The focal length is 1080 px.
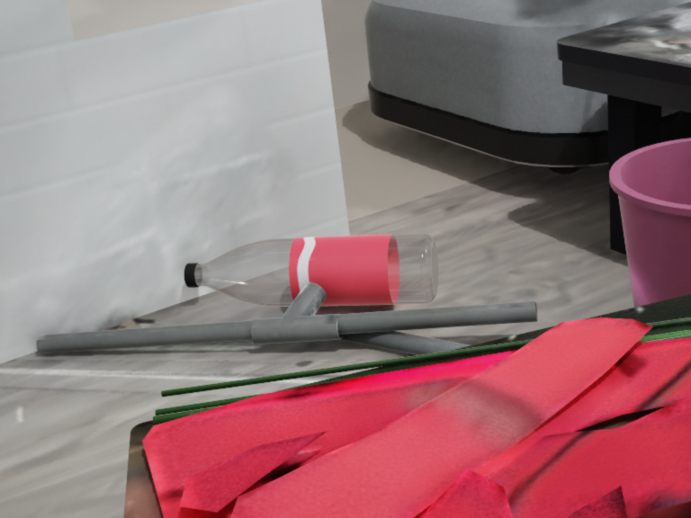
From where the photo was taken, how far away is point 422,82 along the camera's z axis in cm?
169.6

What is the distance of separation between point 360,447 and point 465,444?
0.057m

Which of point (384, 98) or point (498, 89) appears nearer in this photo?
point (498, 89)

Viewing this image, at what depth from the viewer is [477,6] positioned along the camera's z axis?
62.05 inches

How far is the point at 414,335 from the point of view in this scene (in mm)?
1181

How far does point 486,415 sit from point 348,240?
70.0 cm

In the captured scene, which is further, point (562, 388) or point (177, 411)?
point (177, 411)

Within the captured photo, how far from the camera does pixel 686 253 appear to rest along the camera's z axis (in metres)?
0.891

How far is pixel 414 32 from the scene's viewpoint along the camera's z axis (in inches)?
66.00

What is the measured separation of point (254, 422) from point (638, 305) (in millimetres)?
474

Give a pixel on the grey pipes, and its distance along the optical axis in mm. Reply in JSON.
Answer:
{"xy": [283, 330], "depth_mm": 1208}

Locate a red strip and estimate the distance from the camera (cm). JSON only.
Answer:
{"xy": [477, 429], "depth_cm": 59.1}

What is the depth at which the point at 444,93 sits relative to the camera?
1.655 meters

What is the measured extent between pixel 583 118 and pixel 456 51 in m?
0.227

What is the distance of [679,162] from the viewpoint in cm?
102.0

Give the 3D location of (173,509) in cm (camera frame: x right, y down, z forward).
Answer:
(-9.0, 13.1, 56.4)

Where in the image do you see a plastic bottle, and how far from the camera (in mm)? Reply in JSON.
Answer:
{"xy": [279, 279], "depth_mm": 1287}

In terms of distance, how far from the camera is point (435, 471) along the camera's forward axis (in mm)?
561

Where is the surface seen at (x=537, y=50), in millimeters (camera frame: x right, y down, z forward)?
(261, -283, 1469)
